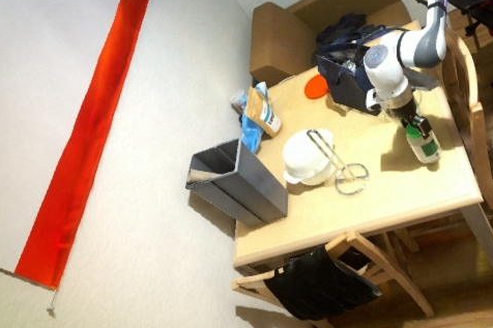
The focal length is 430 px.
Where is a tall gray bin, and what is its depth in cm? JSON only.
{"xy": [247, 187], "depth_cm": 146.5}
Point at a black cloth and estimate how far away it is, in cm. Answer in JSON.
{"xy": [317, 295], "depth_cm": 141.7}
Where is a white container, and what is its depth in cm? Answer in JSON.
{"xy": [328, 167], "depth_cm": 158.6}
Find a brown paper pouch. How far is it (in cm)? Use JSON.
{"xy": [268, 121], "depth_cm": 185.8}
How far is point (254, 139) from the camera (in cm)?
186.0
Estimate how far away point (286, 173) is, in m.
1.642
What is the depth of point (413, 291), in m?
1.756
